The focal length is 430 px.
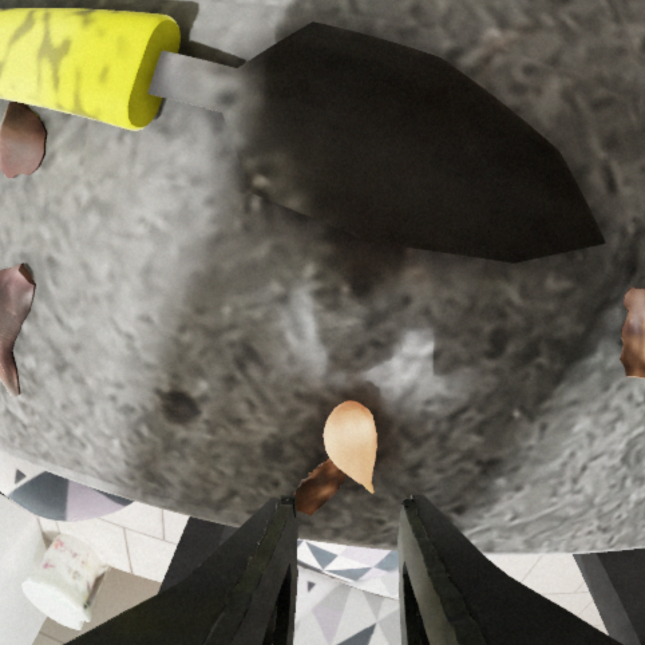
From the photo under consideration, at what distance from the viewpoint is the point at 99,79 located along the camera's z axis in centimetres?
7.5

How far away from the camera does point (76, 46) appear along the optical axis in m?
0.07

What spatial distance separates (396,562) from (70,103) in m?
0.66

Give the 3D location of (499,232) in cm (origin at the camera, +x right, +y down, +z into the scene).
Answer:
(4.2, -2.2, 9.6)

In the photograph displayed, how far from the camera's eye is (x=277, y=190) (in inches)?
3.77

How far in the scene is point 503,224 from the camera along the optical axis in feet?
0.31

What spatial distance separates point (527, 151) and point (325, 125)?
48 millimetres

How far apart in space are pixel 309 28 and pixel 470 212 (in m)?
0.06

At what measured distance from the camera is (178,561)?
1.415 ft

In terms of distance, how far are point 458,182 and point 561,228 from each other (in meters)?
0.03

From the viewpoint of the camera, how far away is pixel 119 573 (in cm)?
136.7

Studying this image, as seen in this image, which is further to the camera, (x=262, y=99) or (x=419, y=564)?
(x=262, y=99)

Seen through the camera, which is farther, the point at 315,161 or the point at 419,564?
the point at 315,161

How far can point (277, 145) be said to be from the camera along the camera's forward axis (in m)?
0.09

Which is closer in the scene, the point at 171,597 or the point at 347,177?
the point at 171,597

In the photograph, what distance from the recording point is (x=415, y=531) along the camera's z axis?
6.1 centimetres

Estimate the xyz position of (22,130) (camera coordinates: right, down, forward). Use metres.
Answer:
(-0.085, -0.053, 0.093)
